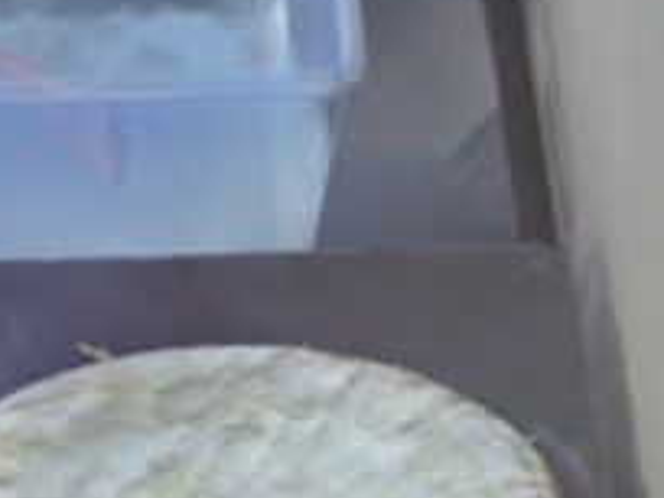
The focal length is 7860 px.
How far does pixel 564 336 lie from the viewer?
345.0 cm

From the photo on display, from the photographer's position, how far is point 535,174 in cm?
384.2

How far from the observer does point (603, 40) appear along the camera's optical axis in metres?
3.506

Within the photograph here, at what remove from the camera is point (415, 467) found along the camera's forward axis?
10.956 feet

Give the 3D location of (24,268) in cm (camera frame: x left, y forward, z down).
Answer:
(13.6, 348.3, 0.9)

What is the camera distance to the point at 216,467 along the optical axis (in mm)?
3336

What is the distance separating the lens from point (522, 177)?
391.0 centimetres

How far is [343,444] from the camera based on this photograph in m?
3.351

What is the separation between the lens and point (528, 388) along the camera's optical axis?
3418mm

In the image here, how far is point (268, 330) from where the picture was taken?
3449 millimetres
